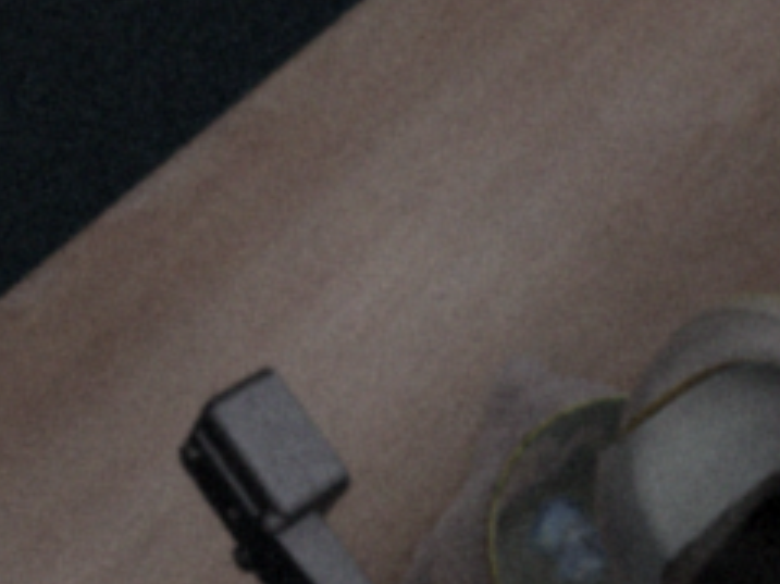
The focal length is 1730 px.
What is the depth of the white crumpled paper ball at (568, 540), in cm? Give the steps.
Physical size ~ 4.5 cm
Opposite edges: (541, 507), (600, 579)
Size in the image = sqrt((600 - 541)**2 + (579 - 507)**2) = 93 px
Distance from the camera = focal length * physical size / size in the image = 1730 * 4.5 / 93 = 83.7 cm
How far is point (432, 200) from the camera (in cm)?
92.9
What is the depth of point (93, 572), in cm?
82.2
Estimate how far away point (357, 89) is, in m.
0.94
